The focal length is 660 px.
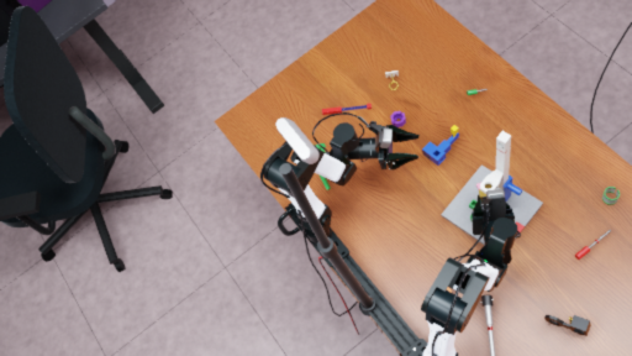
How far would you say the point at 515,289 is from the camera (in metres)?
1.736

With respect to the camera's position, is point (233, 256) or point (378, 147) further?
point (233, 256)

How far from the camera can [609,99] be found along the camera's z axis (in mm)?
2705

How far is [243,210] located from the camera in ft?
9.385

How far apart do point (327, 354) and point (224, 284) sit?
52.7cm

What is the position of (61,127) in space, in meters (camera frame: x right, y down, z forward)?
(-0.871, -0.171, 2.269)

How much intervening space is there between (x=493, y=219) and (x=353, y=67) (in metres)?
0.762

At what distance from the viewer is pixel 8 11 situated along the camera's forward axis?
251.7cm

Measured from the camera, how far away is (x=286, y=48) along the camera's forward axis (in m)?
3.190

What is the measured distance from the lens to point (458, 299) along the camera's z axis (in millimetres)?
1337

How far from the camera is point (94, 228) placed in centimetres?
299.4

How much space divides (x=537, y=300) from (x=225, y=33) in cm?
216.8

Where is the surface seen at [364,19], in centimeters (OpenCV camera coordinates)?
(16.4, -53.3, 223.1)

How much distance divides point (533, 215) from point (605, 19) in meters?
1.478

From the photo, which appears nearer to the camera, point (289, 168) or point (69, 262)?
point (289, 168)

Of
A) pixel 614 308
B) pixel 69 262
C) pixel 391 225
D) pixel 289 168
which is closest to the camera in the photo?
pixel 289 168

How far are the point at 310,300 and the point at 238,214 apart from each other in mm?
511

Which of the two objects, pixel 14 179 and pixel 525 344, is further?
pixel 14 179

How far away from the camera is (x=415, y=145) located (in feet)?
6.509

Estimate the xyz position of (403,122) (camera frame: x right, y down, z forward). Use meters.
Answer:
(0.263, -0.166, 2.009)

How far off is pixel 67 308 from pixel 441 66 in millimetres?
1881

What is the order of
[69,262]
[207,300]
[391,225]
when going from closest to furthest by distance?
1. [391,225]
2. [207,300]
3. [69,262]

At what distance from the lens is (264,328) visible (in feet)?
8.571
